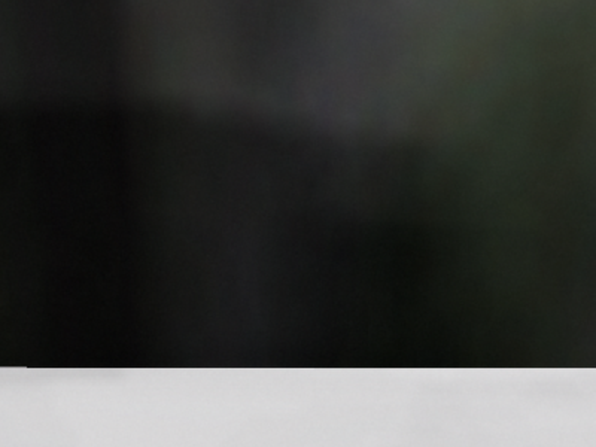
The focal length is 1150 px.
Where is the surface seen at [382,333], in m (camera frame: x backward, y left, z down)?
(-0.122, -0.009, 0.012)

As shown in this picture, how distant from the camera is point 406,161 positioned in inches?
4.61

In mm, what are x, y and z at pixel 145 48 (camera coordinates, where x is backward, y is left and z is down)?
(-119, 16, -18)

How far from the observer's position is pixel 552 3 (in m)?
0.113

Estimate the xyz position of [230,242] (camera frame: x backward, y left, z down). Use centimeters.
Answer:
(-12.3, 0.7, 0.2)

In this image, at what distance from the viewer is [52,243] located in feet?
0.420

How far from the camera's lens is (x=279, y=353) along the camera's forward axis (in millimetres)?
125

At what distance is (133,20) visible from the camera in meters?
0.118

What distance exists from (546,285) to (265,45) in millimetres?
39

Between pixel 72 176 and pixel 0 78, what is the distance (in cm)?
1.3

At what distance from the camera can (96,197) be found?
12.6 cm

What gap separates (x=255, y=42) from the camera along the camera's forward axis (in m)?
0.115

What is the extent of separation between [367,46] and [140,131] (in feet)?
0.086

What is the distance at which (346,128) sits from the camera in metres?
0.116

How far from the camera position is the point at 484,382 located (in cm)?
7.7

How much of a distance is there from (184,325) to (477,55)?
0.043m
